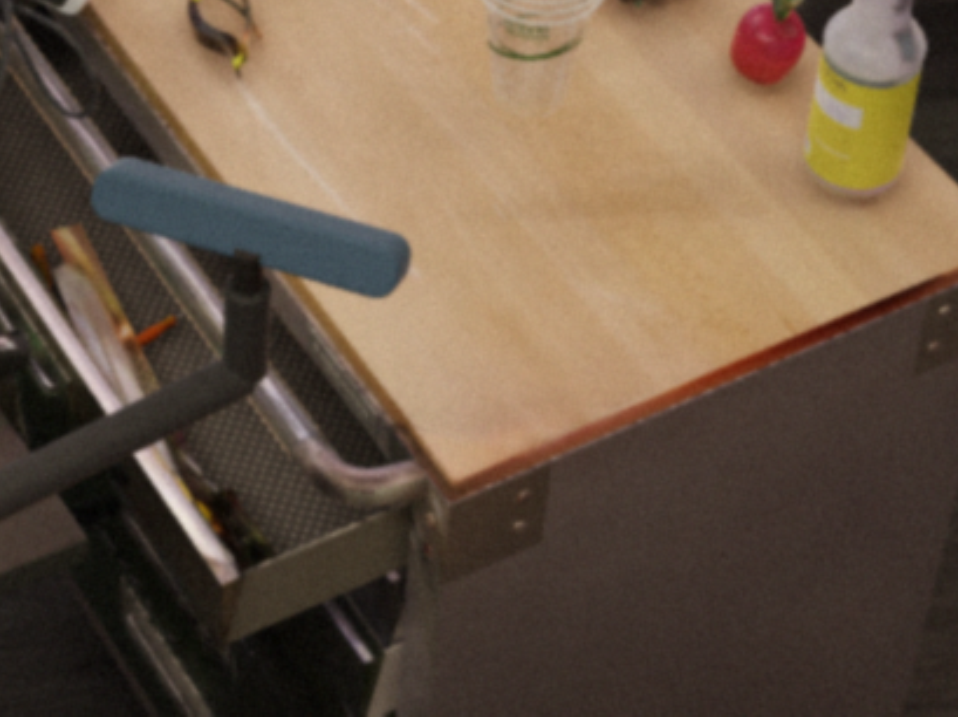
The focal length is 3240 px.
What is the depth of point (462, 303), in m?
2.169
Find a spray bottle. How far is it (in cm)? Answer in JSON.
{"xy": [865, 43], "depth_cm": 216.8}
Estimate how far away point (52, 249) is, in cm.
236.6
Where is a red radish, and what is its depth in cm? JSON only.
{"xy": [774, 26], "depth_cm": 230.6}
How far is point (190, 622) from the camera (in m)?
2.586
